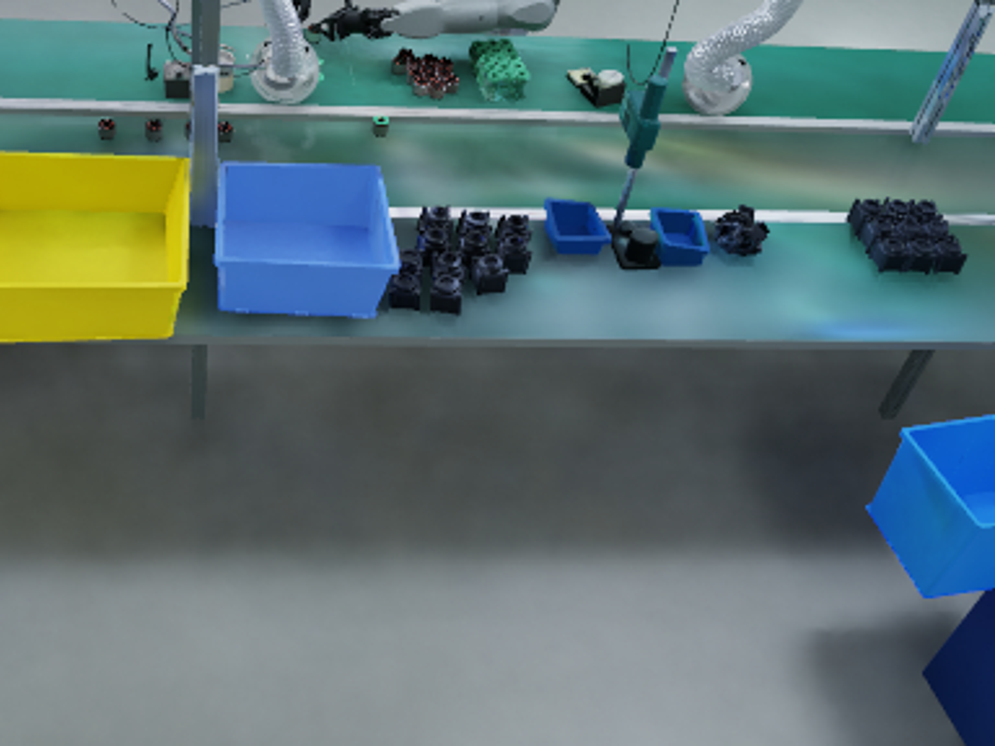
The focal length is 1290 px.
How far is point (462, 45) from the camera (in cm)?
377.1
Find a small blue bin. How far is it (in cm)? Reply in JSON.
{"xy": [563, 216], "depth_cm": 318.5}
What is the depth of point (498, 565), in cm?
337.5
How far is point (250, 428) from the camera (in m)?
3.634
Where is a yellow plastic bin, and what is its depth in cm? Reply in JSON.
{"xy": [40, 229], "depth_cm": 297.3}
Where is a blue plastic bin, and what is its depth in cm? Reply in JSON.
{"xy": [275, 247], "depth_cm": 304.8}
